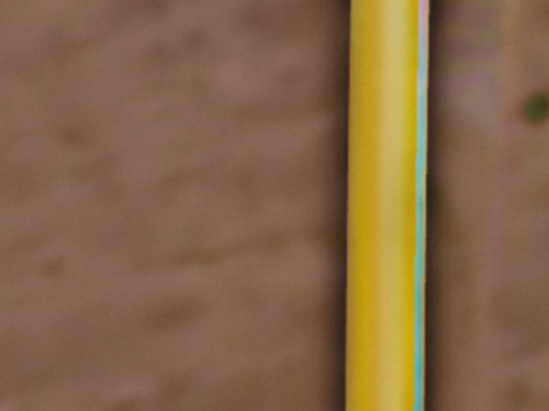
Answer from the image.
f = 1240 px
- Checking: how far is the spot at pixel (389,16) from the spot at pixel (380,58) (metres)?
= 0.004
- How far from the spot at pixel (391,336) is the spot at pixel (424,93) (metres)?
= 0.022
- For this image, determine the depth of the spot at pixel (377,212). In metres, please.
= 0.107
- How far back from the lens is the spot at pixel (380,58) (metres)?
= 0.108
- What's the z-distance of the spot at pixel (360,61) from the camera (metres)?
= 0.109
